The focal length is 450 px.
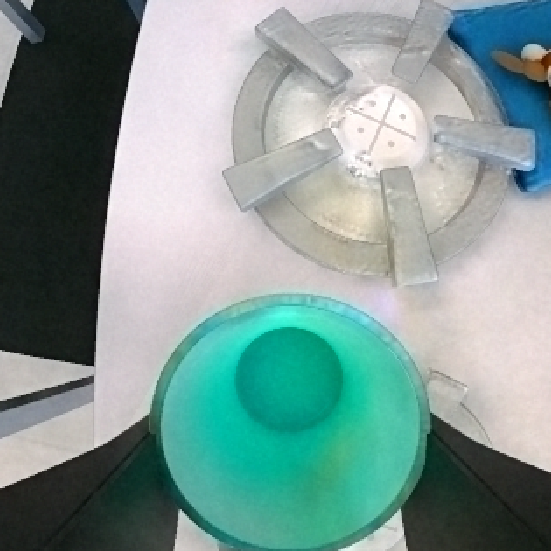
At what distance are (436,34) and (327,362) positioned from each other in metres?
0.152

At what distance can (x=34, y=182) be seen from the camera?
2.394 ft

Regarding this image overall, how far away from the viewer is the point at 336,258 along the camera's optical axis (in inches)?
7.27

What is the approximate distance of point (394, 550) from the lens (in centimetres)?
18.0

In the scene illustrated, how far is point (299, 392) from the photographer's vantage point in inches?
5.45

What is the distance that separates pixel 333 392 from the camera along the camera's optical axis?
138 millimetres

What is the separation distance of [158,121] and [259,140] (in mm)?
54

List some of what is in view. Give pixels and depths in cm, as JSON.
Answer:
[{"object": "green cup", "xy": [237, 450], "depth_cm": 10.6}]

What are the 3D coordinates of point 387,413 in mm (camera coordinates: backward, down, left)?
(-89, 29, -23)

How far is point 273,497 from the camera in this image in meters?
0.091

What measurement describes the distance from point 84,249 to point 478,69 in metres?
0.675

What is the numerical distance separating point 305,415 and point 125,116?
16.3cm

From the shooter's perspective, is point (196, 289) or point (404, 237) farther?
point (196, 289)

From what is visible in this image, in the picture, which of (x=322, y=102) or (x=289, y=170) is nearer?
(x=289, y=170)

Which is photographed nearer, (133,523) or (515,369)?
(133,523)

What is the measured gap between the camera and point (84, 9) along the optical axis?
0.756 m

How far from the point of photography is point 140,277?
199mm

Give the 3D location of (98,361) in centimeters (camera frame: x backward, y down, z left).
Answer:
(-19.7, 4.0, 8.2)
